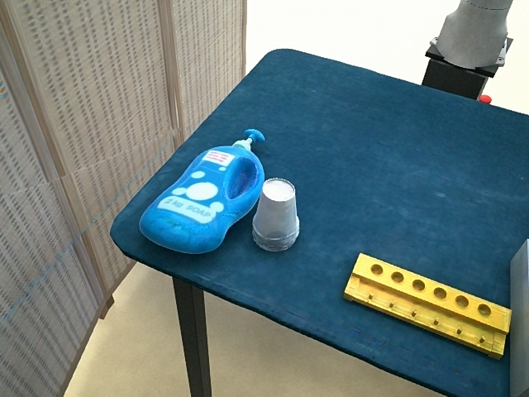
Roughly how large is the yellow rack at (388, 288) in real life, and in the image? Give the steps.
Physical size ≈ 22.4 cm
Edge pixels: (350, 276), (505, 335)
Apparent size = √((505 − 350)² + (335 − 276)²) = 166 px
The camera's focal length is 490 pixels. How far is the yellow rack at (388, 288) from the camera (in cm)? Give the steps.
Depth = focal length × physical size ÷ apparent size = 490 × 22.4 ÷ 166 = 66.1 cm
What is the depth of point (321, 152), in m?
0.946
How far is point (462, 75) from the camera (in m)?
1.188
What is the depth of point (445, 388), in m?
0.638
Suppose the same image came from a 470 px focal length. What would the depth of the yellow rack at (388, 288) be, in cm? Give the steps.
Depth = focal length × physical size ÷ apparent size = 470 × 22.4 ÷ 166 = 63.4 cm
